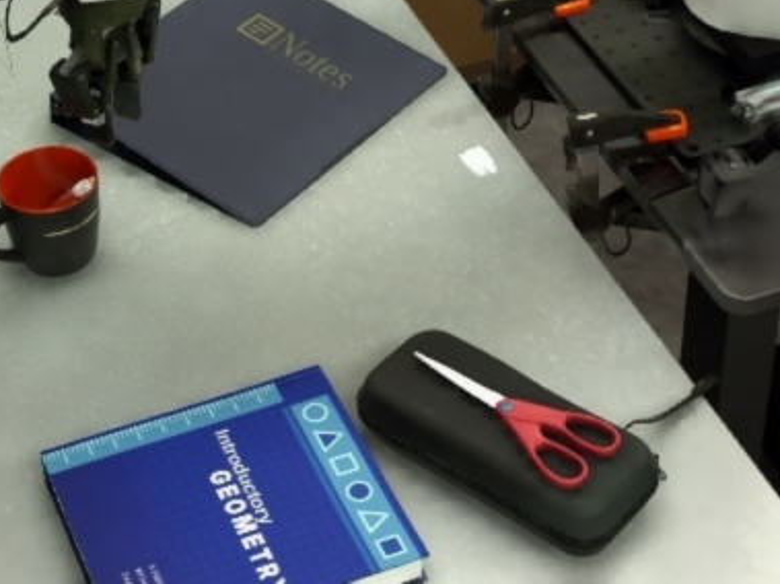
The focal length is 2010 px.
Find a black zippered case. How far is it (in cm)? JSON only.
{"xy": [499, 480], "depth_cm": 149.6}
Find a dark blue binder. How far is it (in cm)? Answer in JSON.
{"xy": [282, 73], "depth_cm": 195.9}
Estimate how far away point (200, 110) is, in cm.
191.8
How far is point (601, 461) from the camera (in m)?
1.490
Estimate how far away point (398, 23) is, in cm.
204.3
